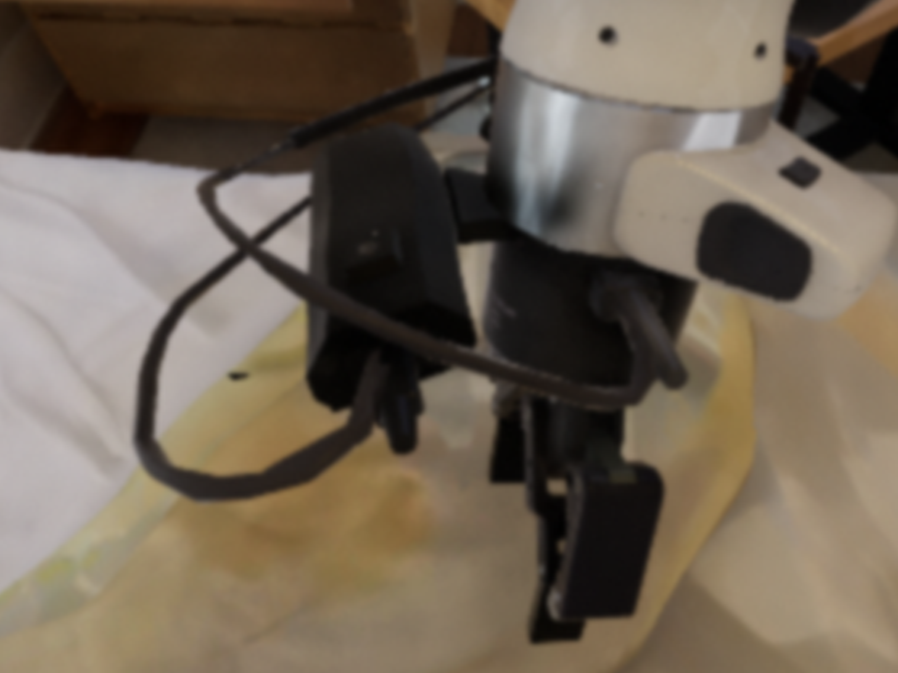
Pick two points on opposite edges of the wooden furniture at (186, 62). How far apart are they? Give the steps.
True size ≈ 76.7 cm
Edges: (61, 58), (411, 70)
Apparent size = √((411 − 61)² + (70 − 58)²) = 350 px
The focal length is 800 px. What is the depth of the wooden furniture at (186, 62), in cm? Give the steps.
Distance = focal length × true size / apparent size = 800 × 76.7 / 350 = 175.3 cm
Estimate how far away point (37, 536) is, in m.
0.628
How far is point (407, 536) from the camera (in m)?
0.468
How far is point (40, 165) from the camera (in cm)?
83.3
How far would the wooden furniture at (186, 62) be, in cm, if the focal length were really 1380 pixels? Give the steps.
Distance = focal length × true size / apparent size = 1380 × 76.7 / 350 = 302.4 cm
